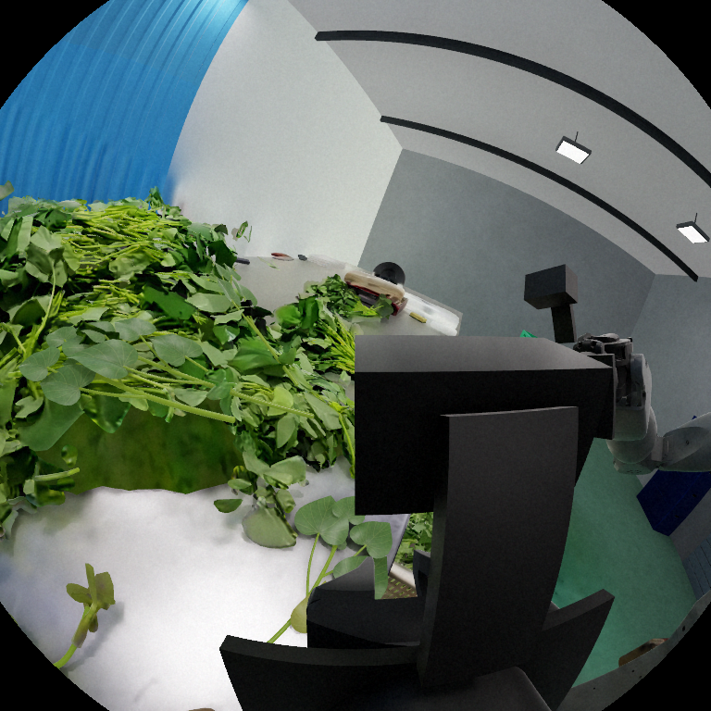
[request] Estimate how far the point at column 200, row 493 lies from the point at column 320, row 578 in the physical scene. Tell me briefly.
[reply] Roughly 17.3 centimetres.
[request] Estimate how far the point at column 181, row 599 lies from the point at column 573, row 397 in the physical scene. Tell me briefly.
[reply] Roughly 33.1 centimetres.
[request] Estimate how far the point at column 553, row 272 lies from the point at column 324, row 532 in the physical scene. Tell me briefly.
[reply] Roughly 35.5 centimetres.
